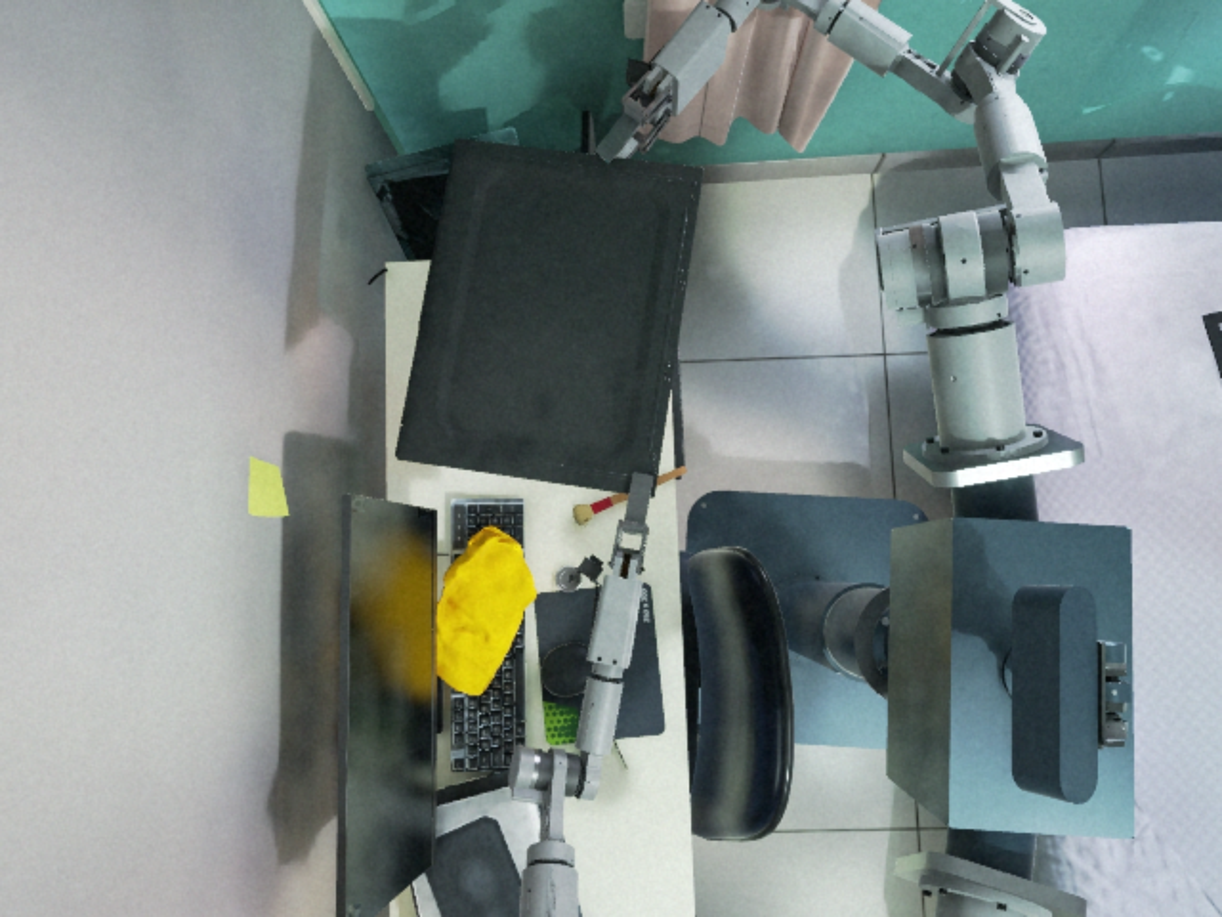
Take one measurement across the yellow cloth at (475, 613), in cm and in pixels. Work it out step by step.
Real span ~ 24.9 cm
Edges: (441, 679), (513, 540)
Span in pixels = sqrt((513 - 441)**2 + (679 - 540)**2) = 157 px
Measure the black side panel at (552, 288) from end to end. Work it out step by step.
Real span ~ 39.8 cm
Edges: (524, 479), (573, 153)
Span in pixels = sqrt((573 - 524)**2 + (479 - 153)**2) = 330 px
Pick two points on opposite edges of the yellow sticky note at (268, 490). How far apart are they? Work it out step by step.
Real span ~ 7.3 cm
Edges: (268, 462), (268, 515)
Span in pixels = 515 - 462 = 53 px
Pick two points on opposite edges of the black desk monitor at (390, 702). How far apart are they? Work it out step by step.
Real span ~ 53.4 cm
Edges: (387, 903), (393, 502)
Span in pixels = sqrt((393 - 387)**2 + (903 - 502)**2) = 401 px
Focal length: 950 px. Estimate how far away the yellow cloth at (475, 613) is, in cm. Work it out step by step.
Depth = focal length * real span / span in pixels = 950 * 24.9 / 157 = 150.7 cm
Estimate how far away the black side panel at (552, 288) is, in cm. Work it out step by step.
Depth = focal length * real span / span in pixels = 950 * 39.8 / 330 = 114.6 cm
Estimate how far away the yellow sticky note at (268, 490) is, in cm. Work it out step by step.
Depth = focal length * real span / span in pixels = 950 * 7.3 / 53 = 130.8 cm
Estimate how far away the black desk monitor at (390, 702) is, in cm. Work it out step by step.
Depth = focal length * real span / span in pixels = 950 * 53.4 / 401 = 126.5 cm
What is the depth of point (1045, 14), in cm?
176.2
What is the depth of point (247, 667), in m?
1.211
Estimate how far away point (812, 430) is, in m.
2.342
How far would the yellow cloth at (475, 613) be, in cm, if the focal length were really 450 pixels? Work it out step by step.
Depth = focal length * real span / span in pixels = 450 * 24.9 / 157 = 71.4 cm
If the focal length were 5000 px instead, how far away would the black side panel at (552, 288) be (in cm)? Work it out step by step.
Depth = focal length * real span / span in pixels = 5000 * 39.8 / 330 = 603.0 cm
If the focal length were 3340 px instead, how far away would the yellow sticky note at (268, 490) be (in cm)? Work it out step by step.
Depth = focal length * real span / span in pixels = 3340 * 7.3 / 53 = 460.0 cm
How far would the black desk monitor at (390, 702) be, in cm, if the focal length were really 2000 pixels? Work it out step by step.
Depth = focal length * real span / span in pixels = 2000 * 53.4 / 401 = 266.3 cm
